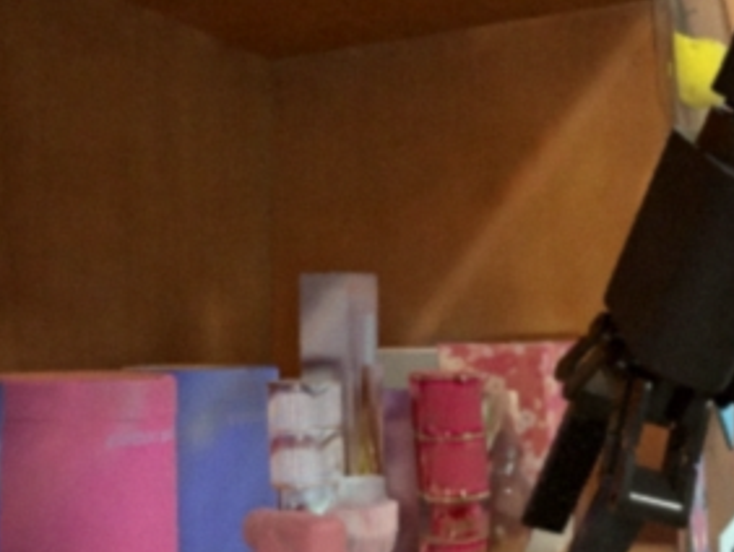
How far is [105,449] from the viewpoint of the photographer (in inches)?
20.94

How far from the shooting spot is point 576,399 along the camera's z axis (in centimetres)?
48.7

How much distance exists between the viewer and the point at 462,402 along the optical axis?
63.2cm

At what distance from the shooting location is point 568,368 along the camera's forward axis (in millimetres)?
499

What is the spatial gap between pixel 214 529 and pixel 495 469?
0.565 feet

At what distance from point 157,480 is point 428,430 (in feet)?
0.518

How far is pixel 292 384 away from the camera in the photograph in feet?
2.001

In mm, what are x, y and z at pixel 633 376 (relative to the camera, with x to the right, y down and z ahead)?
(107, 40, 426)

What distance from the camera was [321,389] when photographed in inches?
24.57

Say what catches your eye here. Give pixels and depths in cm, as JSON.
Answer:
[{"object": "pink segmented tube", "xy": [454, 449], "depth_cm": 62.5}]

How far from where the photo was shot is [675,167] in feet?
1.400

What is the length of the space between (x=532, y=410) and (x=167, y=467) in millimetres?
233

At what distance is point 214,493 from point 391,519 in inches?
4.08

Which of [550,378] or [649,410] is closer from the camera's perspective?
[649,410]

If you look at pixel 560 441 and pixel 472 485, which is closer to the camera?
pixel 560 441

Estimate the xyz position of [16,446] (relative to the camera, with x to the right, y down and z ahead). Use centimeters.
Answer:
(-16.1, 8.1, 53.0)

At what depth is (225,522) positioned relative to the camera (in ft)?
2.032
